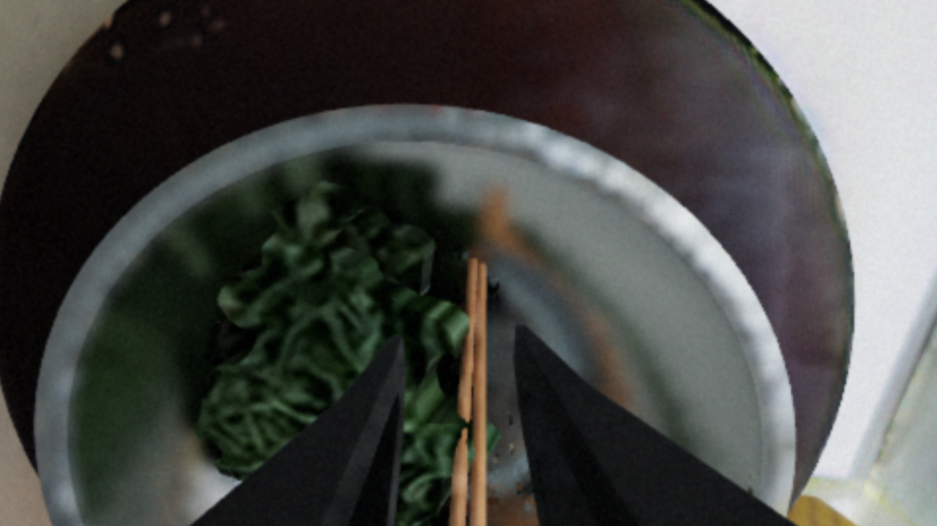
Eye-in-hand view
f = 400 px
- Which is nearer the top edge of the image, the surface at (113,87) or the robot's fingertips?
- The surface at (113,87)
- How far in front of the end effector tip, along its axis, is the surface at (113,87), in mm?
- 80 millimeters
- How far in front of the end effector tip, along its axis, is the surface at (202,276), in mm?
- 29 millimeters
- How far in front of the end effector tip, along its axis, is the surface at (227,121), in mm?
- 76 millimeters
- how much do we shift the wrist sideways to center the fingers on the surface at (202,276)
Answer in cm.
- Left 8.5 centimeters
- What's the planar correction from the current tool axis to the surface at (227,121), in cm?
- Left 8.8 centimeters, up 4.6 centimeters
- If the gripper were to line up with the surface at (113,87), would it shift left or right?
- Left
